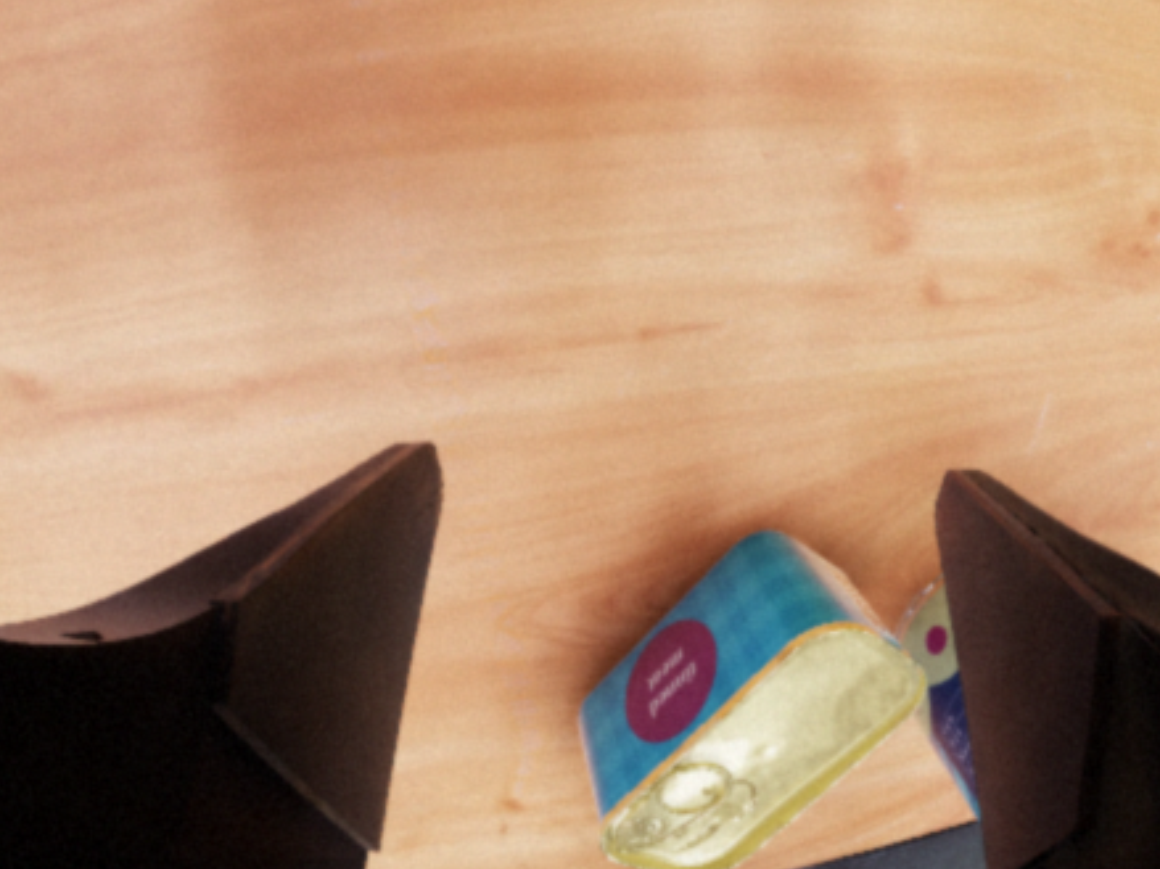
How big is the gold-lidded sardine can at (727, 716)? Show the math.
Actual size ≈ 9.5 cm
Endpoints: (597, 834), (861, 597)
Size in the image = √((861 - 597)² + (834 - 597)²) = 355 px
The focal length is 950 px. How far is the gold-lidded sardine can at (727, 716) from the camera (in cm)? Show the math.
Distance from the camera = focal length × actual size / size in the image = 950 × 9.5 / 355 = 25.4 cm
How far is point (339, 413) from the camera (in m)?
0.210
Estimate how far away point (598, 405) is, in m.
0.230
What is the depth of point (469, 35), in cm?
17.3
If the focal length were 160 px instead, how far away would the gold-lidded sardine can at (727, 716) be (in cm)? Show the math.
Distance from the camera = focal length × actual size / size in the image = 160 × 9.5 / 355 = 4.3 cm
